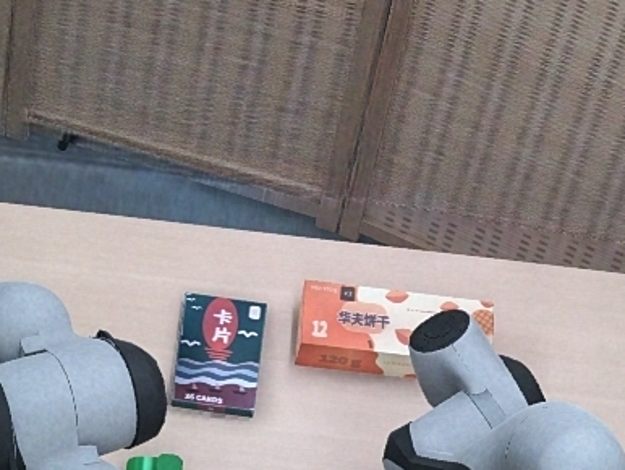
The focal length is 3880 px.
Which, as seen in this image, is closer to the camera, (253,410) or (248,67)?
(253,410)

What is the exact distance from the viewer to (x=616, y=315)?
4609 millimetres

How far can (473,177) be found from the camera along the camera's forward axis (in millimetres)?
5259

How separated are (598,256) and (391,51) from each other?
0.432 meters

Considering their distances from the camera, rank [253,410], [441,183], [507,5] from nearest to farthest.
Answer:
[253,410] < [507,5] < [441,183]

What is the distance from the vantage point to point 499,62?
5.038 m

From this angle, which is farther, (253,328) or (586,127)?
(586,127)

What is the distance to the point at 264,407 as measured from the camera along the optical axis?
4.484 metres

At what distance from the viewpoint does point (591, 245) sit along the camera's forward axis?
17.273 ft

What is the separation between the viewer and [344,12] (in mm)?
5077

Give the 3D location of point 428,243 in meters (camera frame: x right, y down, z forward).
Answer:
(0.162, 0.012, 5.428)

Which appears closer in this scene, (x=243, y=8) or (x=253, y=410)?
(x=253, y=410)

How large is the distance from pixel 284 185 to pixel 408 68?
1.260 feet

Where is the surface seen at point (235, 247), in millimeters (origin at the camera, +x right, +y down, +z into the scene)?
(-91, 14, 4596)

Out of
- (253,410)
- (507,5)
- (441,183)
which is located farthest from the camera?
(441,183)

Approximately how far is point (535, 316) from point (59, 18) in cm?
97.5

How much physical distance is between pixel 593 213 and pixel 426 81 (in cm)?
29.3

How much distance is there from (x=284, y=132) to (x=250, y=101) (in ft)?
0.239

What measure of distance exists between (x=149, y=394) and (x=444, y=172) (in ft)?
5.210

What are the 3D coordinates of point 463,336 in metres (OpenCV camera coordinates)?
(0.158, 0.105, 4.040)

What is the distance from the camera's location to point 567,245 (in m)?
5.289

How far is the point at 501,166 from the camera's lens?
5.212 metres

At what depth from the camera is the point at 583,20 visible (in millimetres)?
4898
